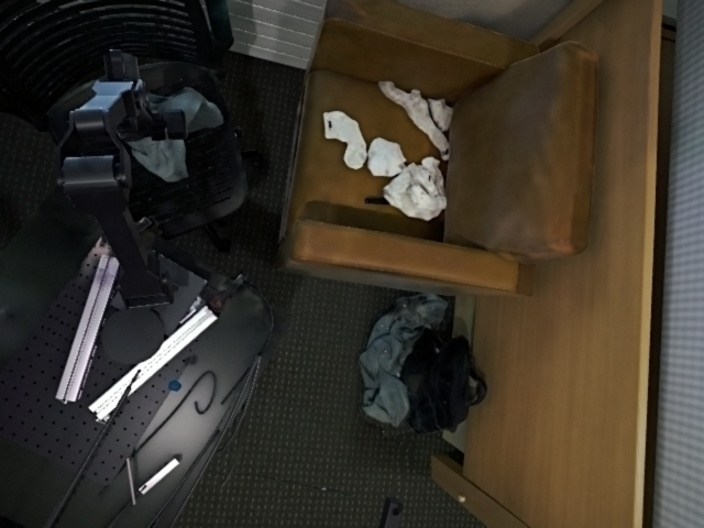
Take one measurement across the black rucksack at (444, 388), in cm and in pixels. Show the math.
Physical span: about 40.5 cm
Opposite edges: (432, 330), (454, 432)
Span in the image = sqrt((454 - 432)^2 + (432 - 330)^2) = 104 px
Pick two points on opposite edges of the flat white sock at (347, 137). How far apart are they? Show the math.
Physical span: about 19.0 cm
Opposite edges: (329, 113), (365, 161)
Span in the image = sqrt((365 - 329)^2 + (161 - 113)^2) = 60 px
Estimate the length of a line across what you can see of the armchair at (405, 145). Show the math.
Physical span: about 89.5 cm
Opposite edges: (294, 130), (594, 173)
Span in the image = sqrt((594 - 294)^2 + (173 - 130)^2) = 303 px
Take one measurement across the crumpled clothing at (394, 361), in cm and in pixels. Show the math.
Physical span: about 56.9 cm
Opposite edges: (376, 426), (413, 295)
Span in the image = sqrt((413 - 376)^2 + (426 - 295)^2) = 136 px
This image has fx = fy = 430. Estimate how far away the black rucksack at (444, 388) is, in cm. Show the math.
Distance = focal length * physical span / span in the image = 430 * 40.5 / 104 = 167.5 cm
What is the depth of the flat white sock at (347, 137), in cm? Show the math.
Distance = focal length * physical span / span in the image = 430 * 19.0 / 60 = 136.2 cm
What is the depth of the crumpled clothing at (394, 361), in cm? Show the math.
Distance = focal length * physical span / span in the image = 430 * 56.9 / 136 = 179.9 cm
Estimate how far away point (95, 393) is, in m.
0.912
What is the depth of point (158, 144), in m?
1.025
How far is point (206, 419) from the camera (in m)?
0.972
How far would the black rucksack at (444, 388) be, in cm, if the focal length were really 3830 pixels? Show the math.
Distance = focal length * physical span / span in the image = 3830 * 40.5 / 104 = 1491.5 cm
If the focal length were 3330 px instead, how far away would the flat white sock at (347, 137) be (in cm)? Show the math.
Distance = focal length * physical span / span in the image = 3330 * 19.0 / 60 = 1054.5 cm
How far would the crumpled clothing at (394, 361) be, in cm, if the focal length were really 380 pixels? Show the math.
Distance = focal length * physical span / span in the image = 380 * 56.9 / 136 = 159.0 cm
